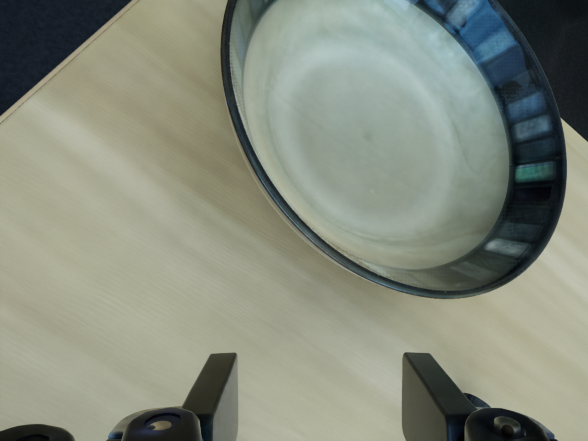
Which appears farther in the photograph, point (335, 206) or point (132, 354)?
point (335, 206)

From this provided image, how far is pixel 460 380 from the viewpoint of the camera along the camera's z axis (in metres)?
0.265

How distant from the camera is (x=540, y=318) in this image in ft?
0.995

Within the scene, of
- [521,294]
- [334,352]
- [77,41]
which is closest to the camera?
[334,352]

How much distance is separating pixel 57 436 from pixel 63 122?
0.181 m

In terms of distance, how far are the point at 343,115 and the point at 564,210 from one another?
0.643 feet

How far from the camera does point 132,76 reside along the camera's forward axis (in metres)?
0.237

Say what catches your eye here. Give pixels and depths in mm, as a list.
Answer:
- bowl (461, 200): 276 mm

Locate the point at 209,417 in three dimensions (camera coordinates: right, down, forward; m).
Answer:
(-0.015, 0.036, 0.083)

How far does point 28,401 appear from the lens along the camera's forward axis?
18.1 cm

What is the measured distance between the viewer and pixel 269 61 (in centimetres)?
24.6

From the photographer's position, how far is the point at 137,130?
230 mm

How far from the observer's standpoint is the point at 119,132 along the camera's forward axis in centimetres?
22.6

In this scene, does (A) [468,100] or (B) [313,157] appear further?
(A) [468,100]

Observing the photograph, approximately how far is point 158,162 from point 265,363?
11.1cm

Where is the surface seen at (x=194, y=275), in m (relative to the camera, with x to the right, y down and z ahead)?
(-0.048, 0.026, 0.221)

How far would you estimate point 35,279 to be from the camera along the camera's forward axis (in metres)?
0.194
